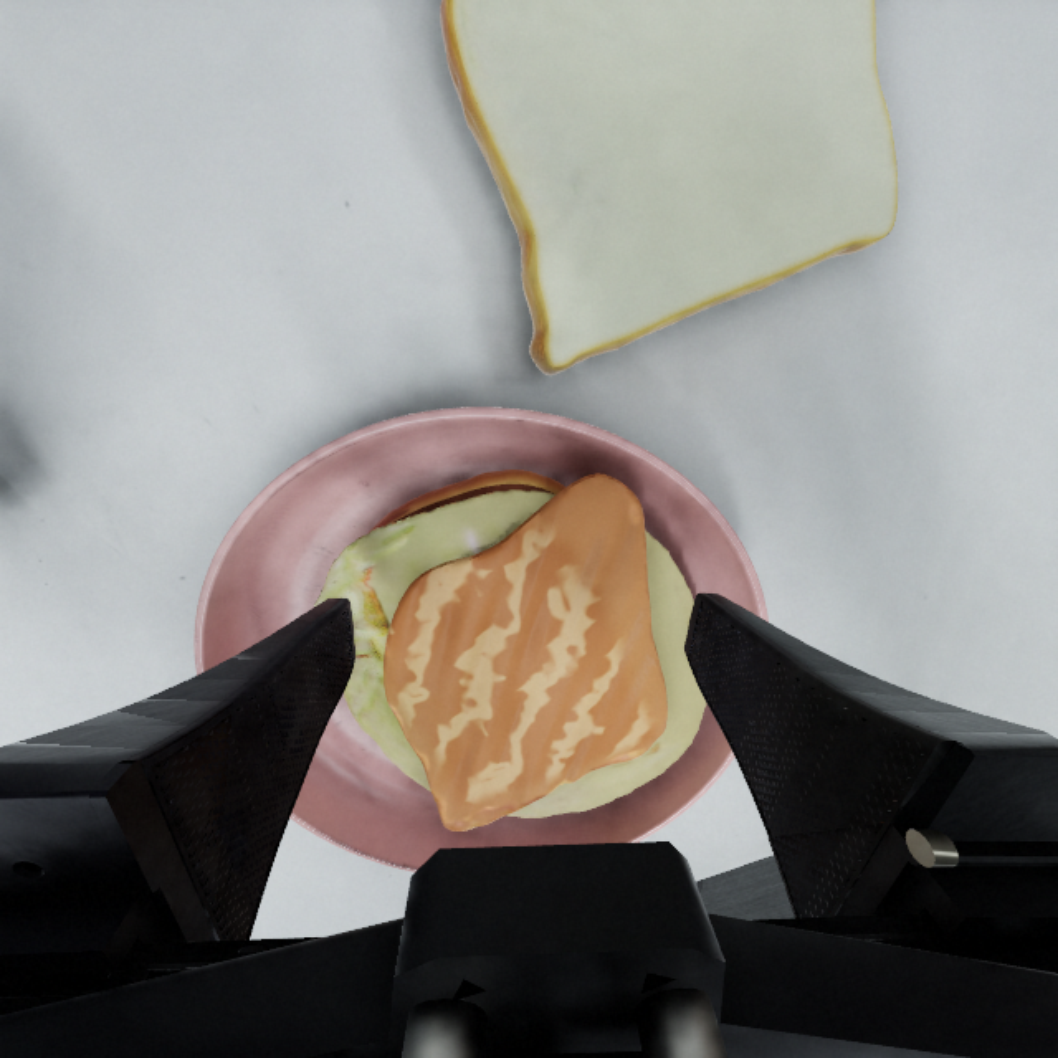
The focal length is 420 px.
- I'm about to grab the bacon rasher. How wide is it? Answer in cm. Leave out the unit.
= 10.7
